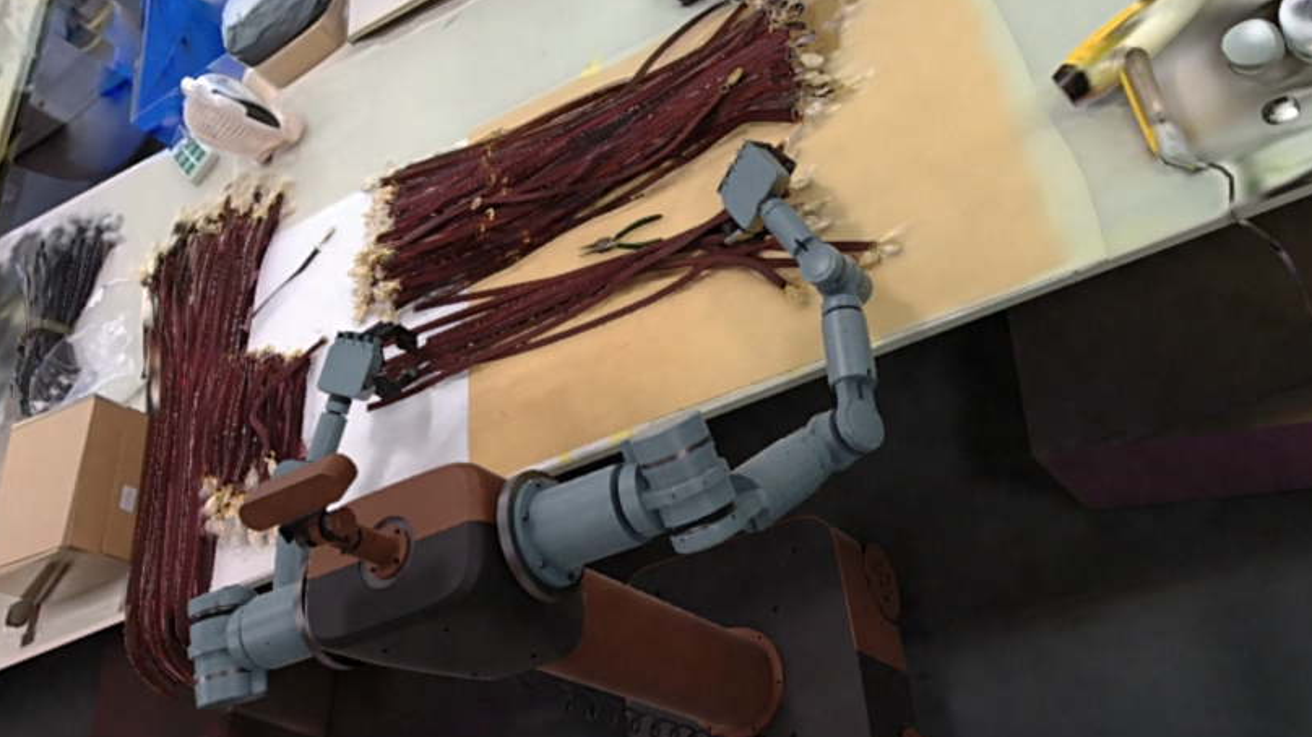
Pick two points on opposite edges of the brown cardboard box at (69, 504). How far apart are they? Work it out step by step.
True size ≈ 45.0 cm
Edge pixels: (46, 605), (96, 393)
Size in pixels = sqrt((96 - 46)^2 + (605 - 393)^2) = 218 px
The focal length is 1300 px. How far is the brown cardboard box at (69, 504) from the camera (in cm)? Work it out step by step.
Distance from the camera = focal length * true size / size in pixels = 1300 * 45.0 / 218 = 268.3 cm
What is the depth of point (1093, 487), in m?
2.30
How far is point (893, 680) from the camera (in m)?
2.32
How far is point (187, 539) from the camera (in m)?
2.50
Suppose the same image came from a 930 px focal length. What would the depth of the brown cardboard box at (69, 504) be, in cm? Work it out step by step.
Distance from the camera = focal length * true size / size in pixels = 930 * 45.0 / 218 = 192.0 cm
